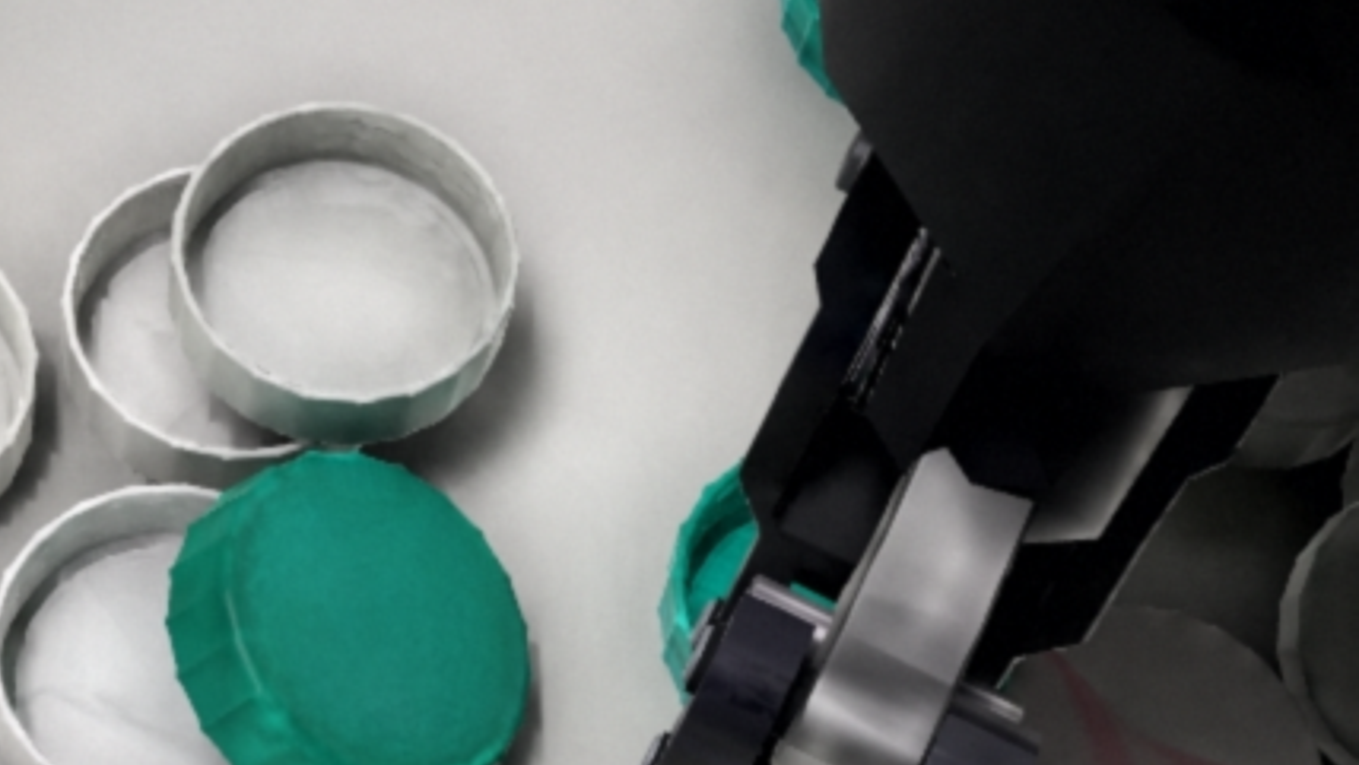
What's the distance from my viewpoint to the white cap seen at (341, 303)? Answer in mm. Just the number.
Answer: 343
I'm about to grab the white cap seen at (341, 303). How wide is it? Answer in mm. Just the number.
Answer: 39
